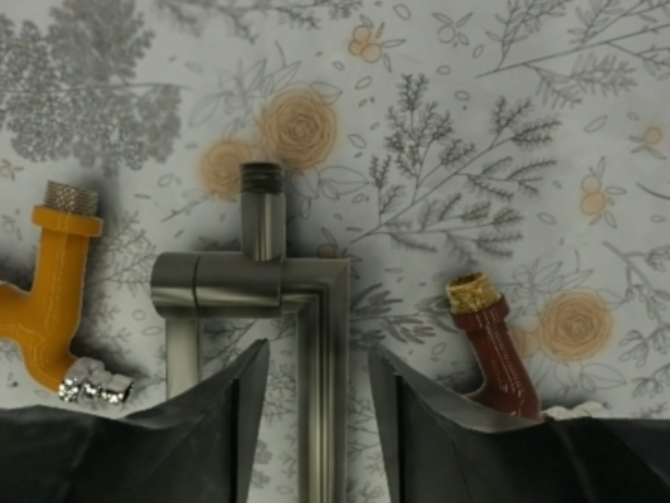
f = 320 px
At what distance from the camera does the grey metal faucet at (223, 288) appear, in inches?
5.4in
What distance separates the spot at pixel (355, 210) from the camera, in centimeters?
17.3cm
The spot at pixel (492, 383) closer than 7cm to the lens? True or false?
false
